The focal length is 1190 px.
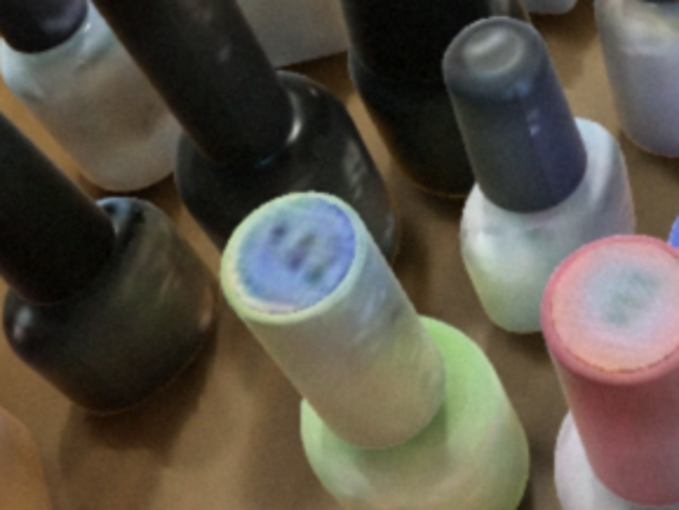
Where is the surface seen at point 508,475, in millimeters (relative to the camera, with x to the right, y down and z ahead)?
(27, 35, 186)

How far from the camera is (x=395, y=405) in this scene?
0.161 metres

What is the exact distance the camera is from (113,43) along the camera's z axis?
0.231 m

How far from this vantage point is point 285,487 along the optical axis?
0.213 meters

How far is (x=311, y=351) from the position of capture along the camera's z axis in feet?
0.476

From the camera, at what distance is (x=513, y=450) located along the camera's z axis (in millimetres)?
186

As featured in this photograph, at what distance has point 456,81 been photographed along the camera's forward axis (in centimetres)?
16.7

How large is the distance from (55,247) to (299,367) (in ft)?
0.204

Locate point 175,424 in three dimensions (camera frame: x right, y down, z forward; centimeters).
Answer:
(-3.0, 3.1, 22.7)

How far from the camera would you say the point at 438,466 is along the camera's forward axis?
0.560 ft

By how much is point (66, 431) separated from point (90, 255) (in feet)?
0.157

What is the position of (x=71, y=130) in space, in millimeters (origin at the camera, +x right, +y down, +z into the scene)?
(-52, -25, 240)

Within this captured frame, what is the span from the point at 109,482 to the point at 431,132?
87 millimetres

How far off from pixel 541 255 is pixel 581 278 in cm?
6.2

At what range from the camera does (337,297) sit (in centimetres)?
13.9

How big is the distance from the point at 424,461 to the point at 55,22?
111 millimetres

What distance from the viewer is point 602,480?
15.4cm

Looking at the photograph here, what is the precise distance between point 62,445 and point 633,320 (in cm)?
13.9
